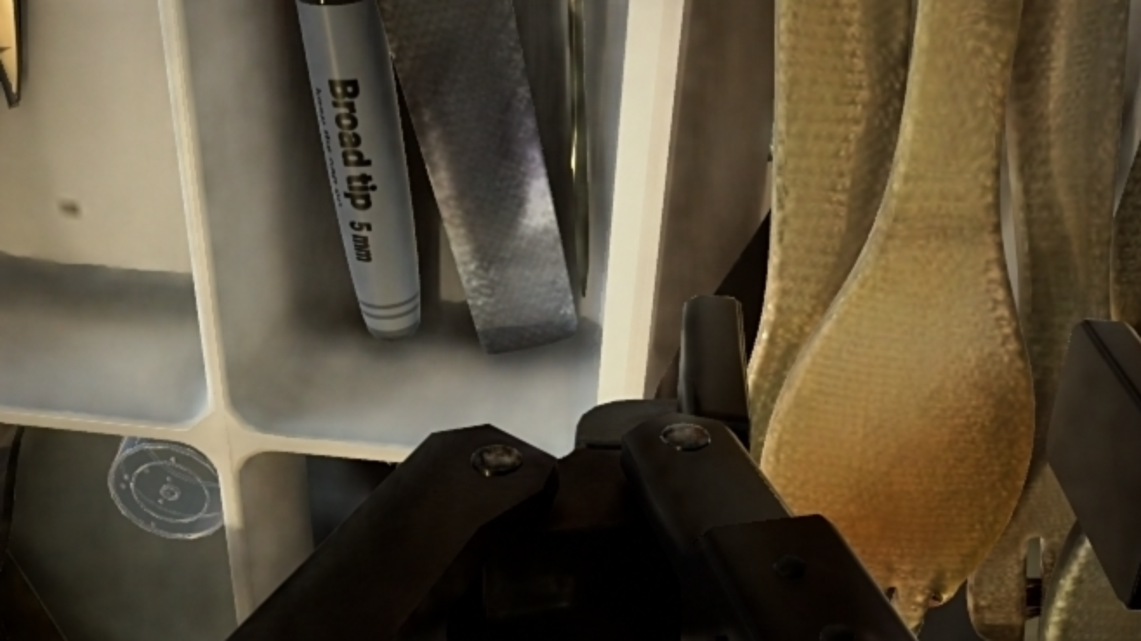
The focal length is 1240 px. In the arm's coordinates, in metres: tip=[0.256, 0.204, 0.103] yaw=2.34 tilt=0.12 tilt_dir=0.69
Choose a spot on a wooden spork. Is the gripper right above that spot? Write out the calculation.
Wooden spork: pixel (912, 464)
Going straight down, the gripper lands at: (834, 128)
Offset right in the image ≈ 0.024 m
Offset up in the image ≈ -0.066 m
Image right, in the arm's axes = (cos(yaw), sin(yaw)) = (cos(2.34), sin(2.34)) = (-0.696, 0.718)
Image up, in the arm's axes = (-sin(yaw), cos(yaw)) = (-0.718, -0.696)
Move = offset right × image right + offset up × image up = 0.024 × (-0.696, 0.718) + (-0.066) × (-0.718, -0.696) = (0.031, 0.063) m
New position = tip + move = (0.256, 0.204) + (0.031, 0.063) = (0.287, 0.267) m
Length of the move = √(0.031² + 0.063²) = 0.070 m
Lined up (within 0.02 m)? 0.070 ≥ 0.02, so no
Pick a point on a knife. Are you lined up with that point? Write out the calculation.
Knife: pixel (450, 72)
Going straight down, the gripper lands at: (834, 128)
Offset right in the image ≈ -0.081 m
Offset up in the image ≈ -0.004 m
Image right, in the arm's axes = (cos(yaw), sin(yaw)) = (cos(2.34), sin(2.34)) = (-0.696, 0.718)
Image up, in the arm's axes = (-sin(yaw), cos(yaw)) = (-0.718, -0.696)
Move = offset right × image right + offset up × image up = -0.081 × (-0.696, 0.718) + (-0.004) × (-0.718, -0.696) = (0.059, -0.055) m
New position = tip + move = (0.256, 0.204) + (0.059, -0.055) = (0.315, 0.149) m
Length of the move = √(0.059² + (-0.055)²) = 0.081 m
Lined up (within 0.02 m)? 0.081 ≥ 0.02, so no
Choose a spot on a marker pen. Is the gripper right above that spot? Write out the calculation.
Marker pen: pixel (336, 46)
Going straight down, the gripper lands at: (834, 128)
Offset right in the image ≈ -0.106 m
Offset up in the image ≈ 0.000 m
Image right, in the arm's axes = (cos(yaw), sin(yaw)) = (cos(2.34), sin(2.34)) = (-0.696, 0.718)
Image up, in the arm's axes = (-sin(yaw), cos(yaw)) = (-0.718, -0.696)
Move = offset right × image right + offset up × image up = -0.106 × (-0.696, 0.718) + 0.000 × (-0.718, -0.696) = (0.074, -0.076) m
New position = tip + move = (0.256, 0.204) + (0.074, -0.076) = (0.330, 0.128) m
Length of the move = √(0.074² + (-0.076)²) = 0.106 m
Lined up (within 0.02 m)? 0.106 ≥ 0.02, so no
